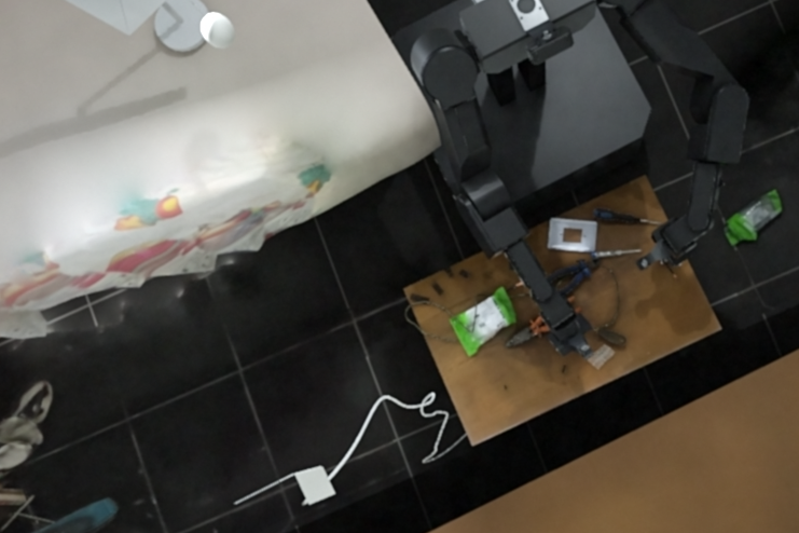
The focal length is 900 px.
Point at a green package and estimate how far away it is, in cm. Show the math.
Pixel: (740, 221)
Edges: (728, 239), (779, 200)
Apparent size = sqrt((779 - 728)^2 + (239 - 200)^2) = 64 px
Actual size ≈ 19.1 cm
Distance = focal length * actual size / apparent size = 900 * 19.1 / 64 = 268.6 cm
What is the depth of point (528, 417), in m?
2.282
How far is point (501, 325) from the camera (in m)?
2.255
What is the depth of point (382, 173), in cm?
235.5
